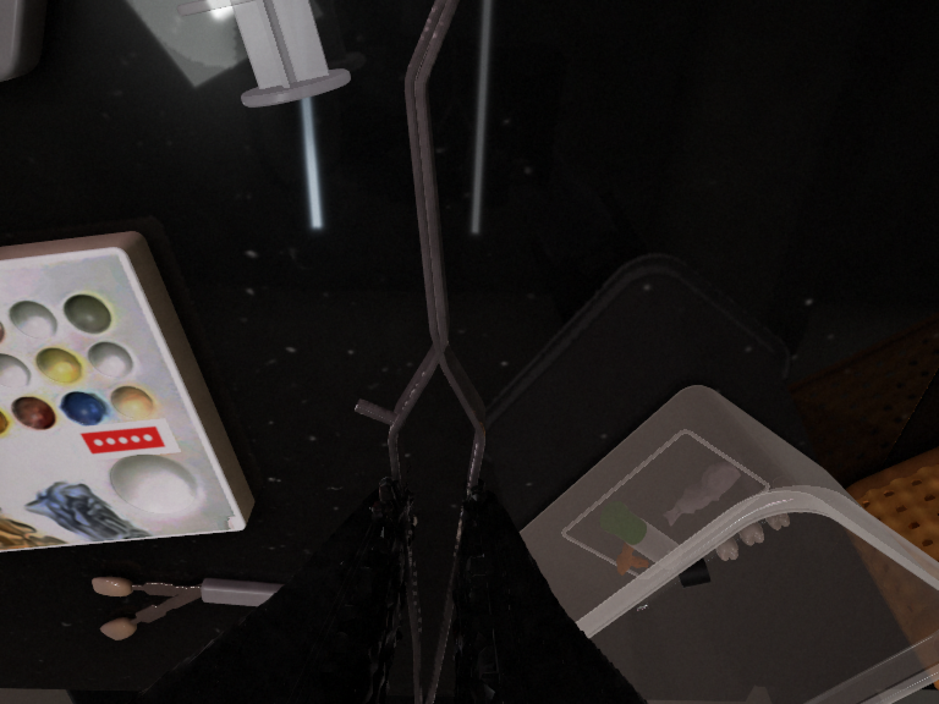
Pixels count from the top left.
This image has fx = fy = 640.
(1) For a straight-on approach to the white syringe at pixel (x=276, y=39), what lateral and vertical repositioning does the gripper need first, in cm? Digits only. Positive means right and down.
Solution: (-3.1, -6.2)
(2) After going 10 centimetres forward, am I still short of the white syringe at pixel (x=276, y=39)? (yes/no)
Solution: No.
